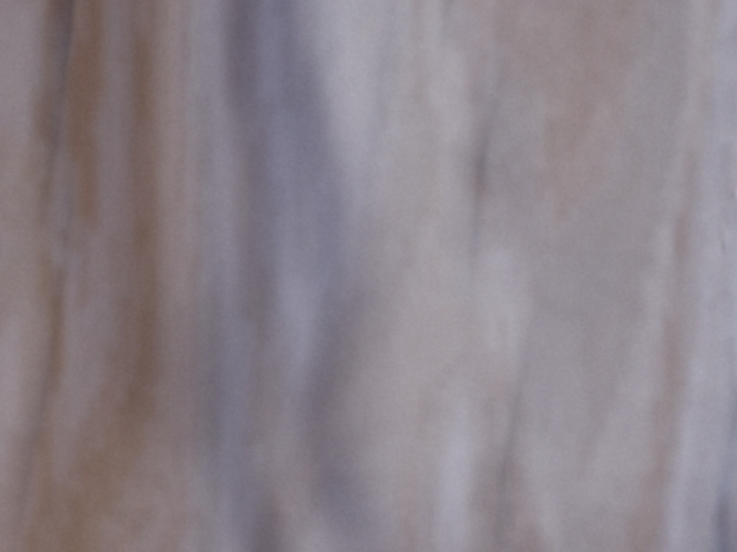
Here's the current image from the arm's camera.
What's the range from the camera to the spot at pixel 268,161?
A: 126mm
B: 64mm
B
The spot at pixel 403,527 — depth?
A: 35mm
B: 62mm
B
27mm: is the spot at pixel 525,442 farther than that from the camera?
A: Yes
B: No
A
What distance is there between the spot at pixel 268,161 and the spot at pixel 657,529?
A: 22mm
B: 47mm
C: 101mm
A
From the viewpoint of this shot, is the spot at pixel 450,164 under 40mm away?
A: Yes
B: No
B
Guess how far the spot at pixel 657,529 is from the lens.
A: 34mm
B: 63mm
B
